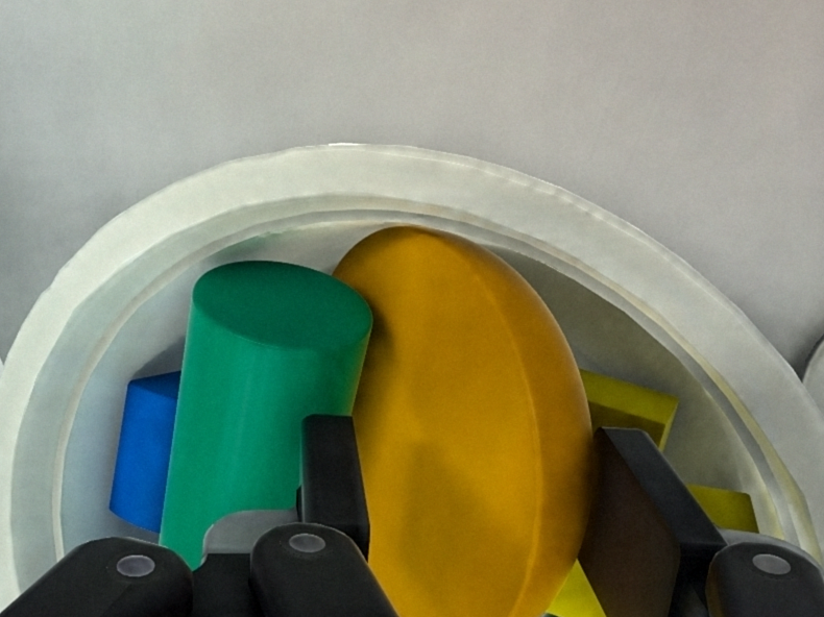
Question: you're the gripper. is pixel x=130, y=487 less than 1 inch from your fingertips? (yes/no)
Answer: no

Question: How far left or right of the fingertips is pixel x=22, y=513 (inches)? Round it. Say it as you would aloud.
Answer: left: three inches

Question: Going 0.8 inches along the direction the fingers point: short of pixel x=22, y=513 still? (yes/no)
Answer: yes

